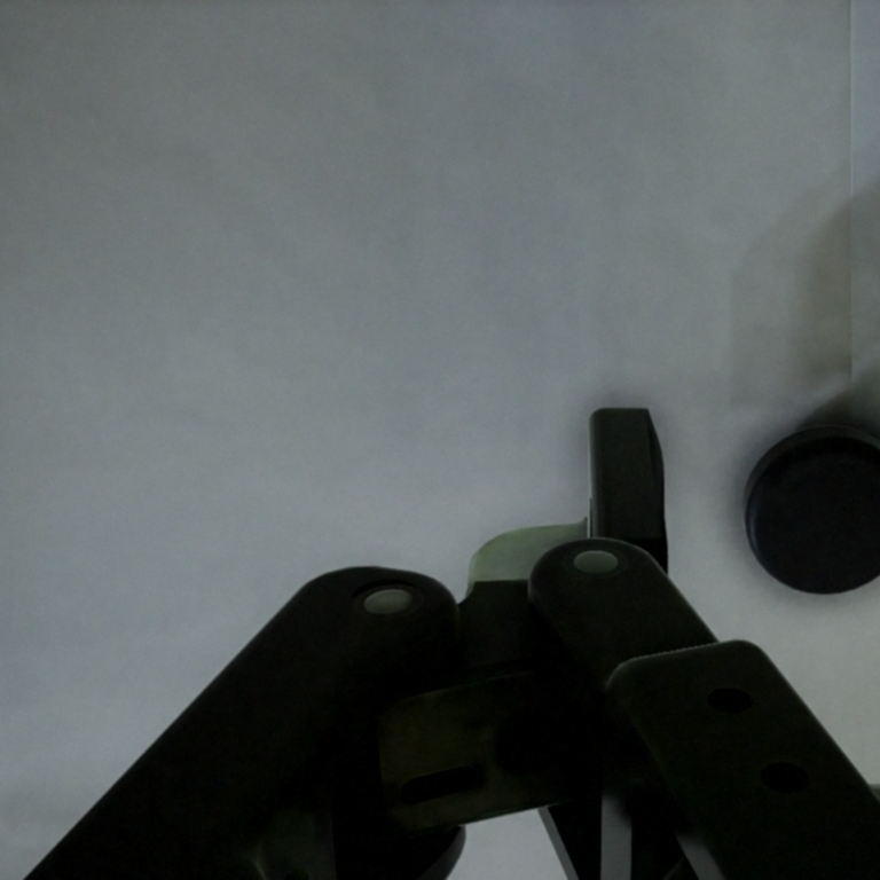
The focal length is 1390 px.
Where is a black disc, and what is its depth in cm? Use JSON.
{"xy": [826, 496], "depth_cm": 17.4}
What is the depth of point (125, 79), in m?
0.160
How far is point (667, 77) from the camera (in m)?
0.161
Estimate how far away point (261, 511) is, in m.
0.182
